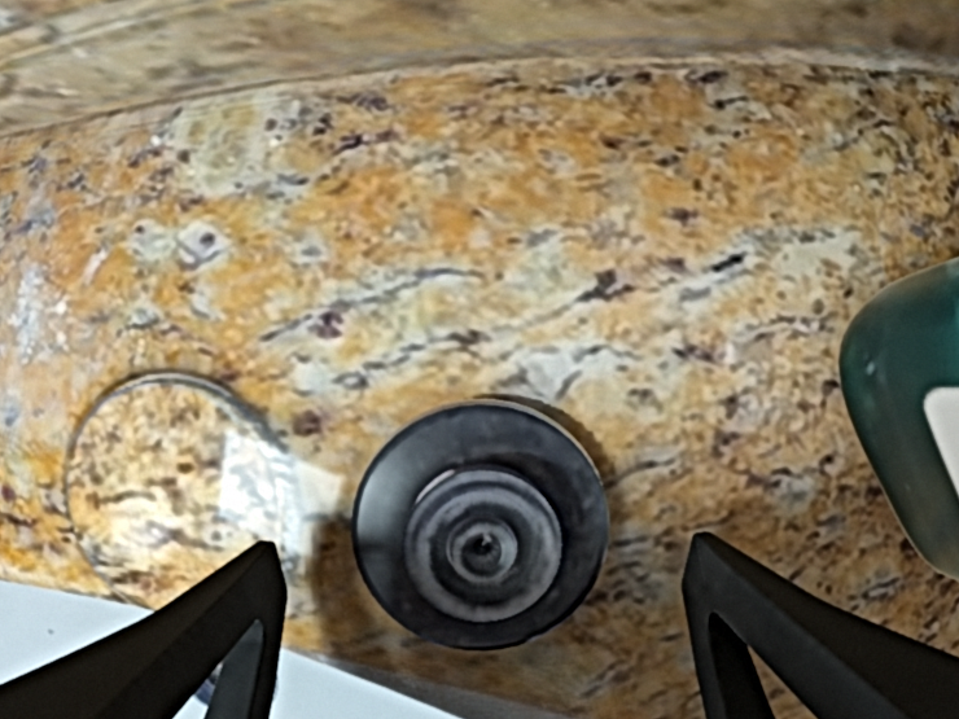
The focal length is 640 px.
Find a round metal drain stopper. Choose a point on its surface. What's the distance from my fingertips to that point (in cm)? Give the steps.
Where the fingertips would meet: at (485, 571), depth ≈ 10.5 cm
Round metal drain stopper: at (463, 556), depth ≈ 10.0 cm
Forward = object depth − fingertip depth = 10.0 − 10.5 = -0.5 cm
Right of the fingertips ≈ -0.4 cm
Down from the fingertips ≈ -0.5 cm
Distance = √(forward² + right² + down²) = √((-0.5)² + (-0.4)² + (-0.5)²) = 0.8 cm
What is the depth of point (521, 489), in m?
0.10
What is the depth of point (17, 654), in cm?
24.0
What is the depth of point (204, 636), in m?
0.07
